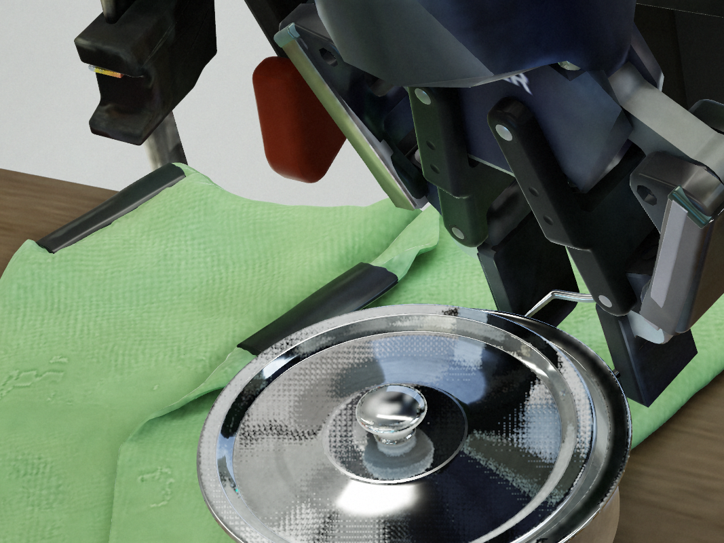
1. Give the depth of pixel (714, 334) relative to the camera. Give it in cm. Round it.
Looks like 75 centimetres.
2. Estimate how far from the lens pixel (52, 33) is. Give it in cm. Round it.
Close to 225 centimetres.
3. i need the depth for pixel (695, 432)
Give it in cm. Round it.
Pixel (695, 432) sits about 74 centimetres away.
4. I want the depth gap: how far behind pixel (600, 275) is pixel (177, 427), in cm? Round it.
Around 11 centimetres, I think.
5. Is pixel (395, 191) nearer than 100 centimetres to the camera or not? Answer yes or no.
Yes
6. How far apart are pixel (714, 334) and pixel (177, 427) in real space, point to point, in cm? Round it.
They're about 15 centimetres apart.
7. Report the depth value at pixel (345, 198). Give it in cm. Round it.
202 centimetres or so.
